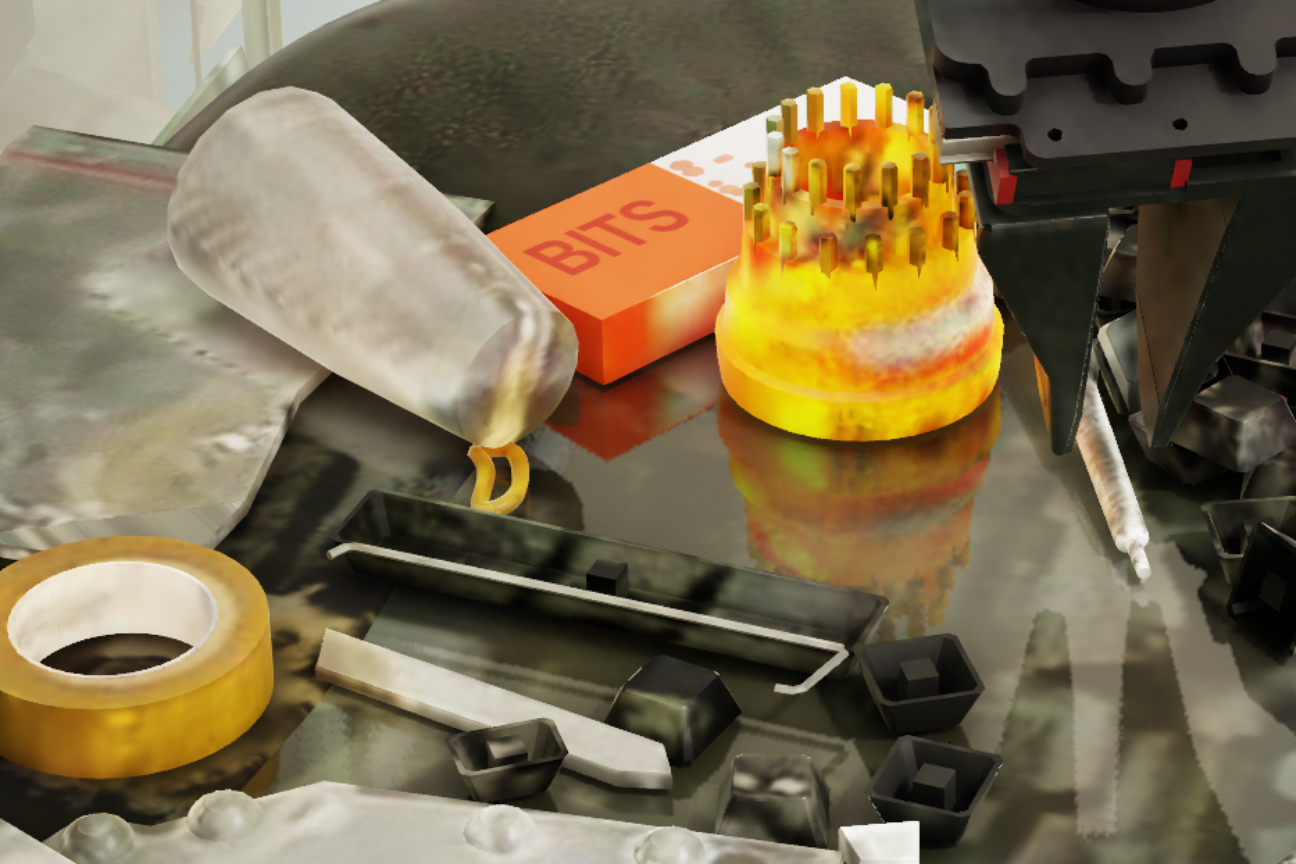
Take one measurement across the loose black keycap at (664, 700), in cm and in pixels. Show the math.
Physical size ≈ 1.8 cm
Opposite edges: (627, 681), (723, 730)
Apparent size = √((723 − 627)² + (730 − 681)²) = 108 px
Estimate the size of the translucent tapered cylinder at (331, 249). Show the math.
Physical size ≈ 8.4 cm
Opposite edges: (200, 137), (538, 426)
Apparent size = √((538 − 200)² + (426 − 137)²) = 445 px
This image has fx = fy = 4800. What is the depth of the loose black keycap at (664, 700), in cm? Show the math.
Depth = focal length × physical size / apparent size = 4800 × 1.8 / 108 = 80.0 cm
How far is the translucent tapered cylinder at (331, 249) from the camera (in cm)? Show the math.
Depth = focal length × physical size / apparent size = 4800 × 8.4 / 445 = 90.6 cm
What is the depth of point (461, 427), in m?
0.847
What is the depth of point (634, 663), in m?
0.808
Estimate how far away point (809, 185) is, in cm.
85.1
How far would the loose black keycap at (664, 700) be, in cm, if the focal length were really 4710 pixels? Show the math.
Depth = focal length × physical size / apparent size = 4710 × 1.8 / 108 = 78.5 cm
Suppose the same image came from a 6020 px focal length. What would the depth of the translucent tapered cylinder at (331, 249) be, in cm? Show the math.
Depth = focal length × physical size / apparent size = 6020 × 8.4 / 445 = 113.6 cm
